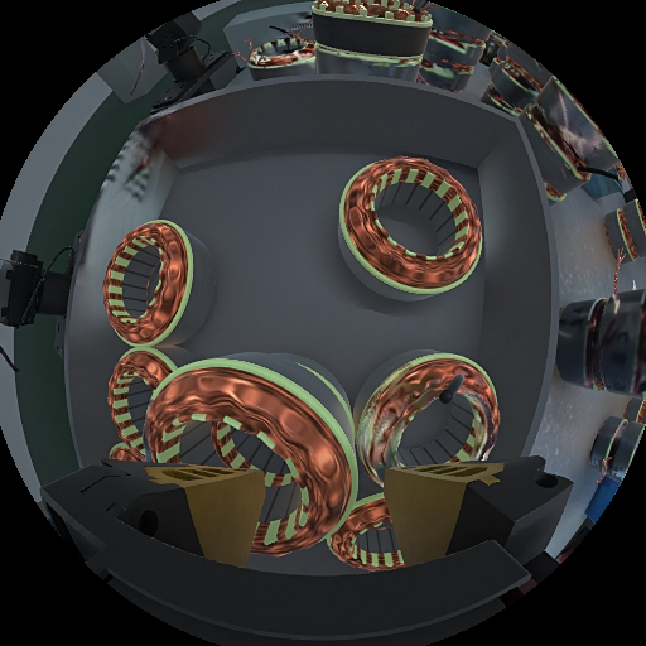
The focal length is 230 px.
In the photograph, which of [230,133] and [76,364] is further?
[230,133]

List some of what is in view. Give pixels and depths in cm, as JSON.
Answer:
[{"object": "stator", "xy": [297, 419], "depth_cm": 7.6}]

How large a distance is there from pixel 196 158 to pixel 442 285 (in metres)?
0.29

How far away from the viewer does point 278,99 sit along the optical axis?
0.435 feet

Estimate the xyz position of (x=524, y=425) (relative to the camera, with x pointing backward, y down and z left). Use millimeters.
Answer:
(-104, 69, -135)

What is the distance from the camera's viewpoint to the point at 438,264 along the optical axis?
134 mm

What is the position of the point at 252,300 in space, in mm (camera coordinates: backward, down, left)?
(-198, -19, 61)

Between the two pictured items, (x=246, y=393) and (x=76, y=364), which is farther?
(x=76, y=364)

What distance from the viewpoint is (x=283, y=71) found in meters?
0.18

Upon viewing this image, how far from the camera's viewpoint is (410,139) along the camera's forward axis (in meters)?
0.17

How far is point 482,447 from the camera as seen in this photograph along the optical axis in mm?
119

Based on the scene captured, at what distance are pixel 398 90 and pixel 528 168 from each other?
0.412ft

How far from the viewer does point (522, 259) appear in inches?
5.17

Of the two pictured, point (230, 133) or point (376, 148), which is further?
point (376, 148)

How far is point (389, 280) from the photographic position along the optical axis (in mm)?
144

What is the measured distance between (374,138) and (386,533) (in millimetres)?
410

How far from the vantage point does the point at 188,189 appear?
0.21 metres

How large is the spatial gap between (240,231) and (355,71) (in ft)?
0.65
